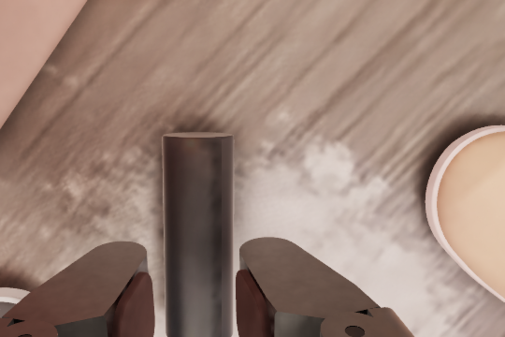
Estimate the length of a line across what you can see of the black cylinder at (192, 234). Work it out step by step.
Real size ≈ 2.9 cm
Edges: (163, 234), (233, 234)
Apparent size = 233 − 163 = 70 px
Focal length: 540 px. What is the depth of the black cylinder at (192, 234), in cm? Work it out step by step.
Depth = focal length × real size / apparent size = 540 × 2.9 / 70 = 22.4 cm
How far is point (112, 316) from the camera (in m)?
0.16
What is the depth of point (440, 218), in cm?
23.1
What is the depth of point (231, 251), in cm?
22.6
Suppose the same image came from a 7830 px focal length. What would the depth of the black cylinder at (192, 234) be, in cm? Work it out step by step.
Depth = focal length × real size / apparent size = 7830 × 2.9 / 70 = 324.4 cm
